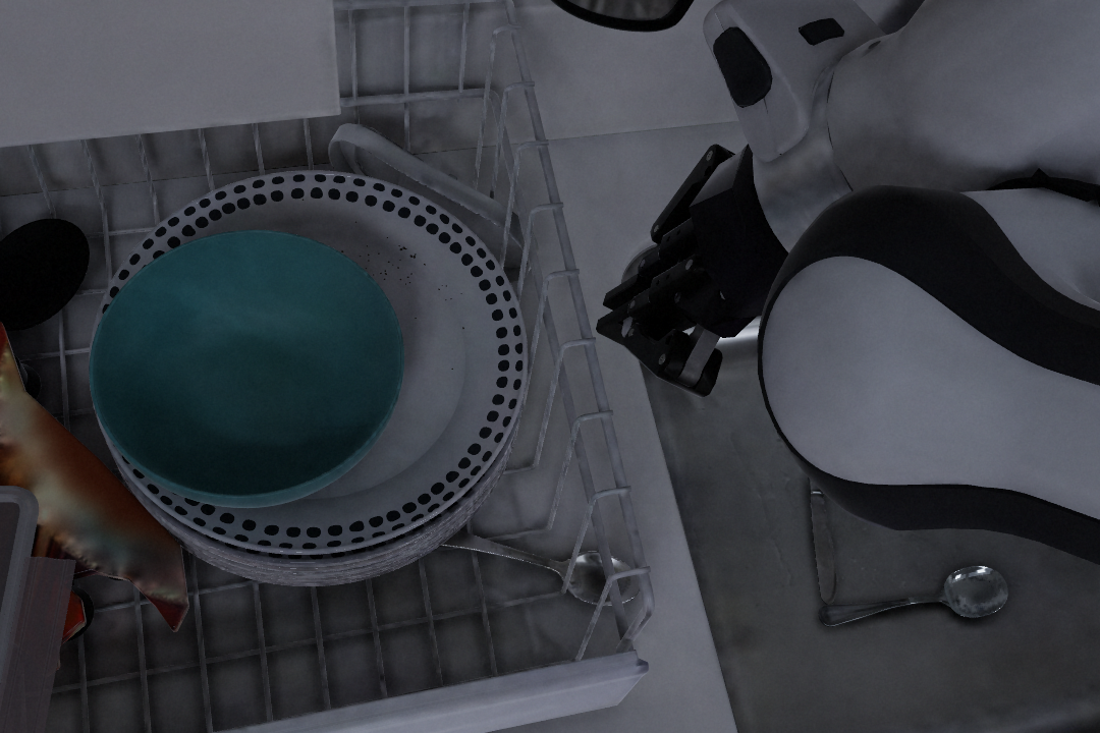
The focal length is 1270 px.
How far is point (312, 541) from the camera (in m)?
0.734
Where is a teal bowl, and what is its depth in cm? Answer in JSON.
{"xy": [289, 385], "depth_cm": 78.7}
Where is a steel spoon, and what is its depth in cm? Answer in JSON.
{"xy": [461, 540], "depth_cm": 83.0}
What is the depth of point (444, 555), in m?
0.836
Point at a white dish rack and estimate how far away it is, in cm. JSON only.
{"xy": [599, 690], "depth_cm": 72.0}
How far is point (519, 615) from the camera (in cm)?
82.6
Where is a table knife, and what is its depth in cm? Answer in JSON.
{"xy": [826, 564], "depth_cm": 102.1}
